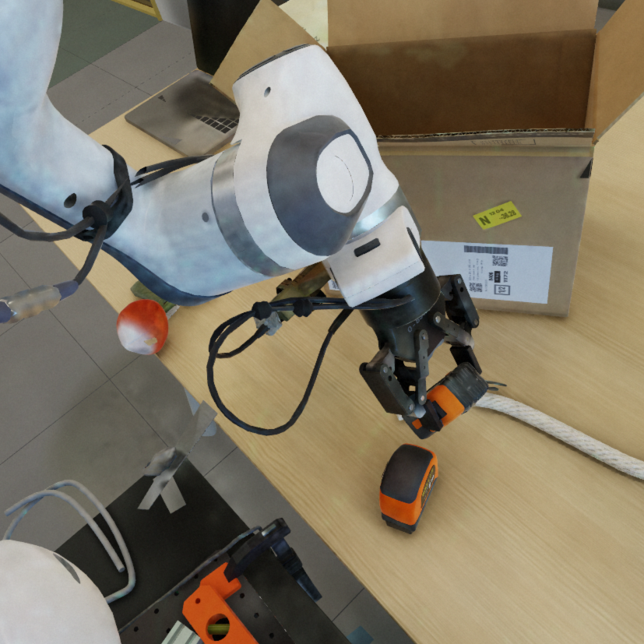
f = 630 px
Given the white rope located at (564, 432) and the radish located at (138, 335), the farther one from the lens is the radish.
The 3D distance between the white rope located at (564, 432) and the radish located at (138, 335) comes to 563 mm.
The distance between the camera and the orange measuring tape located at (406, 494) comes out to 623 mm.
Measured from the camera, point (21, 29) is 256 mm away.
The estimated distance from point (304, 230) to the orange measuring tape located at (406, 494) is 338 mm.
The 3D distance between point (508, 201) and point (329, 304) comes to 302 mm.
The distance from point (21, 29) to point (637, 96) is 514 mm.
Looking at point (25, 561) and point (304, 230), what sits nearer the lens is point (25, 561).
